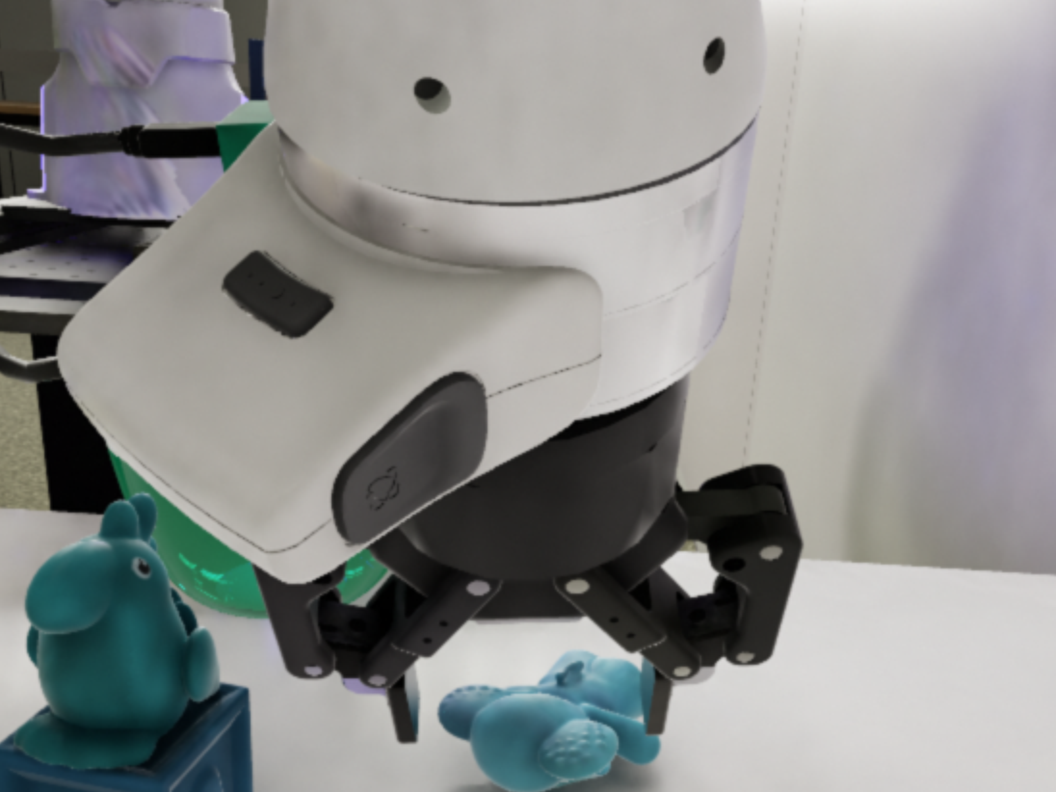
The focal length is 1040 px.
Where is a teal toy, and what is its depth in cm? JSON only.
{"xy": [137, 671], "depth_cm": 29.3}
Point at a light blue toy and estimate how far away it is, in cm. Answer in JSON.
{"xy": [513, 742], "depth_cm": 35.6}
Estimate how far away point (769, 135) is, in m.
1.763
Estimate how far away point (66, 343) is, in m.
0.176
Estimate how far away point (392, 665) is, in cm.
29.9
